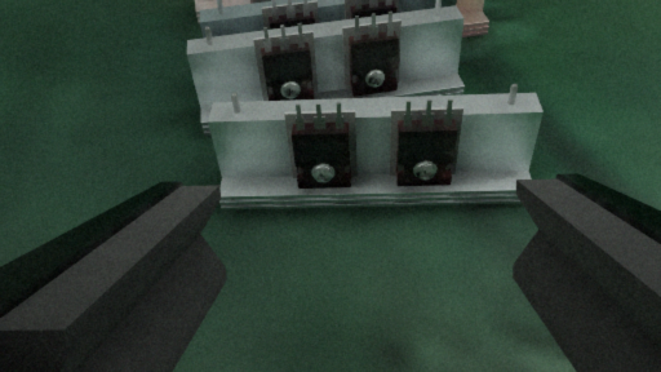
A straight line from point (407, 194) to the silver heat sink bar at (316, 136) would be 3.3 cm long.
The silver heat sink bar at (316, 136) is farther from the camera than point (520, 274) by 5.5 cm.
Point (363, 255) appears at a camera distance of 16.8 cm.
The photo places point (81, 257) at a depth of 7.3 cm.
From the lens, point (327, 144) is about 16.5 cm away.
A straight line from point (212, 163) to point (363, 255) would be 6.4 cm long.
